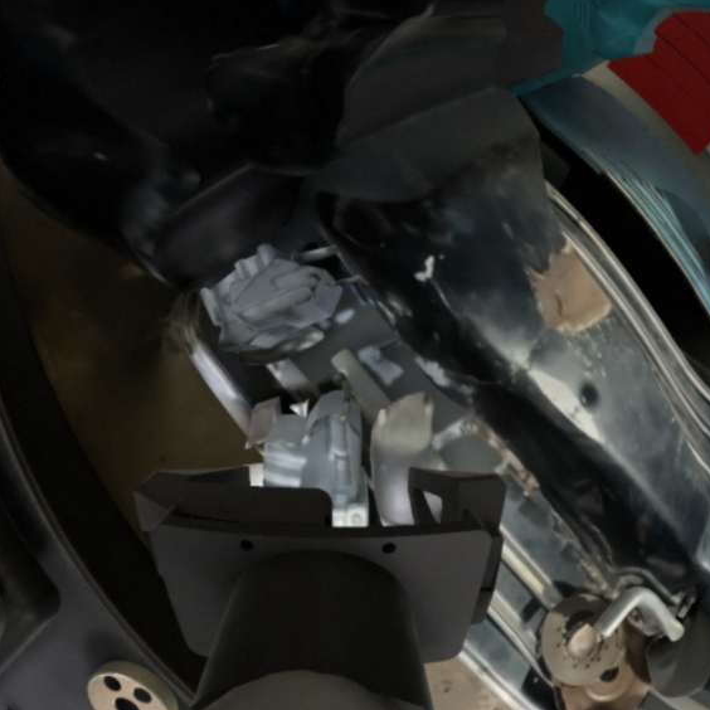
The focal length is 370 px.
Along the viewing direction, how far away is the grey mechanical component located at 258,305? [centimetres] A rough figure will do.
22 cm

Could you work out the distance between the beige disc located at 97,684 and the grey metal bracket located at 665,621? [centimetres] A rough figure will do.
54 cm

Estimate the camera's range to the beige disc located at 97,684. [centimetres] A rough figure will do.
21 cm

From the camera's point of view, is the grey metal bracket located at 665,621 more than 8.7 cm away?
yes

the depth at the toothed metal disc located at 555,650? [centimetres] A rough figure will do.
21 cm

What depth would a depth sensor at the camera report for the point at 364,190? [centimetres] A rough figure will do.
23 cm

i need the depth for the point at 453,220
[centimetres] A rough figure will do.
21 cm

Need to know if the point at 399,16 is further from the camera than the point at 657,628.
no

